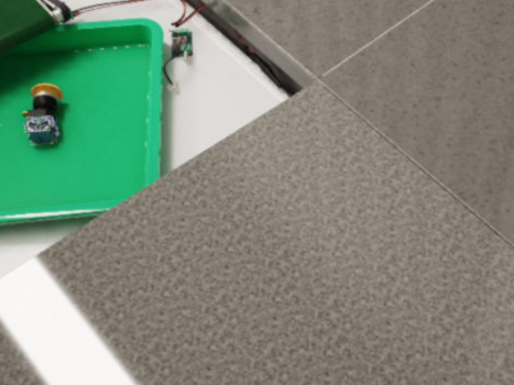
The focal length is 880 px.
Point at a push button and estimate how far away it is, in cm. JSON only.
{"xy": [40, 130], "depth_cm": 105.9}
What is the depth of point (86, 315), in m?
0.834
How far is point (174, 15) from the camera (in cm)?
123.7
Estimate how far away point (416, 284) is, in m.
0.862
